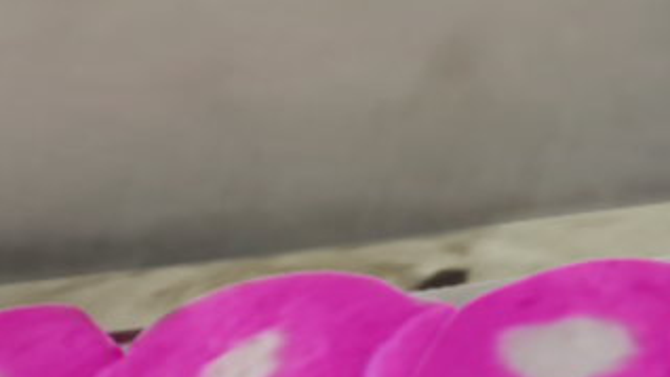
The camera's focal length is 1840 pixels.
what depth is the cracker near 306,329 at
Report lengths in cm. Roughly is fine. Answer: approximately 41 cm
what depth is the spot at pixel 49,363 at
Report lengths in cm. Roughly is fine. Answer: approximately 43 cm
what depth is the spot at pixel 220,340 at
Report lengths in cm. Roughly is fine. Answer: approximately 42 cm
what depth is the spot at pixel 169,348 at
Report lengths in cm. Roughly is fine. Answer: approximately 42 cm
what depth is the spot at pixel 649,272 at
Report lengths in cm. Roughly is fine. Answer: approximately 39 cm
what depth is the spot at pixel 239,287 at
Report lengths in cm. Roughly is fine. Answer: approximately 44 cm
